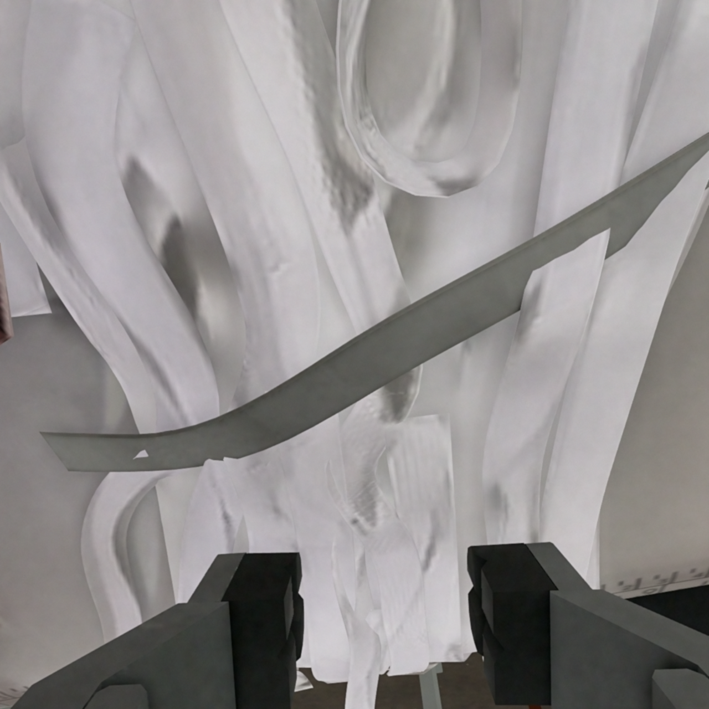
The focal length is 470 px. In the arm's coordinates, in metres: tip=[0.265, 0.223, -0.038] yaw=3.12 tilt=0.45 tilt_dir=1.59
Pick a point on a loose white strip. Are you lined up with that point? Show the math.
Loose white strip: pixel (364, 695)
Where the gripper would land: (381, 537)
Gap right in the image ≈ -0.006 m
Gap up in the image ≈ -0.070 m
Image right, in the arm's axes = (cos(yaw), sin(yaw)) = (cos(3.12), sin(3.12)) = (-1.000, 0.022)
Image up, in the arm's axes = (-sin(yaw), cos(yaw)) = (-0.022, -1.000)
Move = gap right × image right + gap up × image up = -0.006 × (-1.000, 0.022) + (-0.070) × (-0.022, -1.000) = (0.008, 0.070) m
New position = tip + move = (0.265, 0.223) + (0.008, 0.070) = (0.273, 0.293) m
Distance to move = √(0.008² + 0.070²) = 0.070 m
Lined up (within 0.02 m)? 0.070 ≥ 0.02, so no
